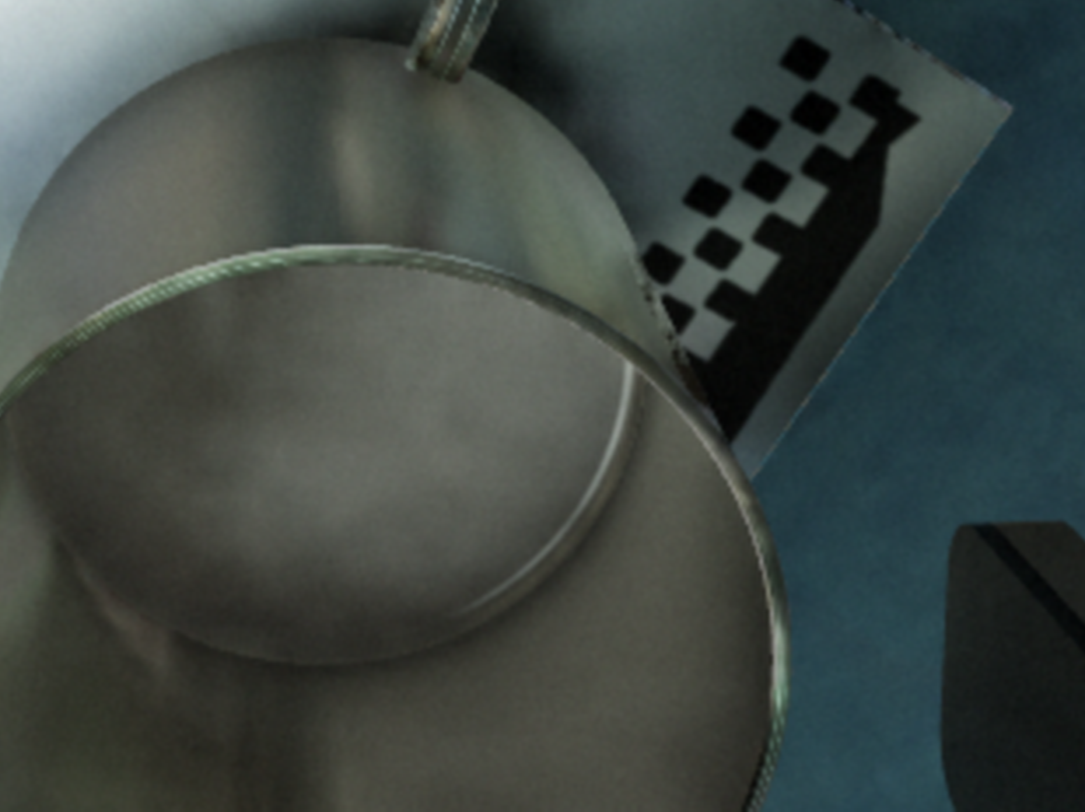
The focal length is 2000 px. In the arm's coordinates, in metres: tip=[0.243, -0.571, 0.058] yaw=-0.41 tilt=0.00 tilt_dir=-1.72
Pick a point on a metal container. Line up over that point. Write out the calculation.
Metal container: pixel (456, 533)
Going straight down, the gripper lands at: (333, 361)
Gap right in the image ≈ 0.013 m
Gap up in the image ≈ -0.020 m
Image right, in the arm's axes = (cos(yaw), sin(yaw)) = (cos(-0.41), sin(-0.41)) = (0.917, -0.399)
Image up, in the arm's axes = (-sin(yaw), cos(yaw)) = (0.399, 0.917)
Move = gap right * image right + gap up * image up = 0.013 * (0.917, -0.399) + (-0.020) * (0.399, 0.917) = (0.004, -0.024) m
Goal = tip + move = (0.243, -0.571) + (0.004, -0.024) = (0.247, -0.595) m
Distance to move = sqrt(0.004^2 + (-0.024)^2) = 0.024 m
Already lined up (within 0.02 m)? 0.024 >= 0.02, so no
